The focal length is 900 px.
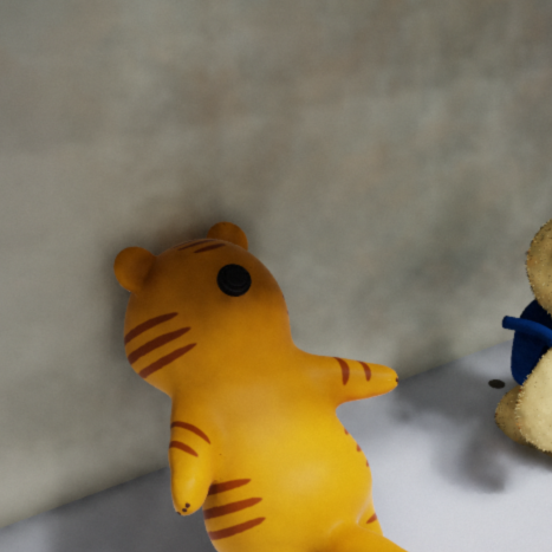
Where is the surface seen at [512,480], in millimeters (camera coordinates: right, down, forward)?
(103, 89, 385)

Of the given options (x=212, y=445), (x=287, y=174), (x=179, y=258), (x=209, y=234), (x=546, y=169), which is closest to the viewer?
(x=212, y=445)

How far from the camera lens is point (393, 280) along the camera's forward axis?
1.427 ft

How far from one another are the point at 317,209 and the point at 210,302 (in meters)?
0.097

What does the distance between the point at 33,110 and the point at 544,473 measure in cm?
25.8

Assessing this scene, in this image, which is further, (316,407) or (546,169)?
(546,169)

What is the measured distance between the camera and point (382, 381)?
34.1cm

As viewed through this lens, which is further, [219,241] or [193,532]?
[193,532]

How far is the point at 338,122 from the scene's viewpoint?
1.264 feet

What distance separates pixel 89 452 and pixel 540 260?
8.10 inches

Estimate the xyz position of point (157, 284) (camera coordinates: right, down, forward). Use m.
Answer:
(-0.042, 0.003, 0.327)

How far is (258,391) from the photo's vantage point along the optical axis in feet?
1.053

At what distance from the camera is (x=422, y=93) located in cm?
40.3

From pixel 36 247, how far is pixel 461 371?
23.5cm

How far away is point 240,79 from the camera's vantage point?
354 mm

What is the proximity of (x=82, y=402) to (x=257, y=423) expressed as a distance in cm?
9.0

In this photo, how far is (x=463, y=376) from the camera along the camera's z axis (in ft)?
1.522

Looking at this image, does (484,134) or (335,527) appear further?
(484,134)

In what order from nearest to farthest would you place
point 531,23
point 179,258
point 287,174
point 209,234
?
point 179,258
point 209,234
point 287,174
point 531,23

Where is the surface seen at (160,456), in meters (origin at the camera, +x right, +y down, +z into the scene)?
(-0.051, 0.080, 0.400)

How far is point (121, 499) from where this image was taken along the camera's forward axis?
38.5cm

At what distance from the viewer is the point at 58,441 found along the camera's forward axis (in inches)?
14.61

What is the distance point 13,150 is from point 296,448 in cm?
14.3
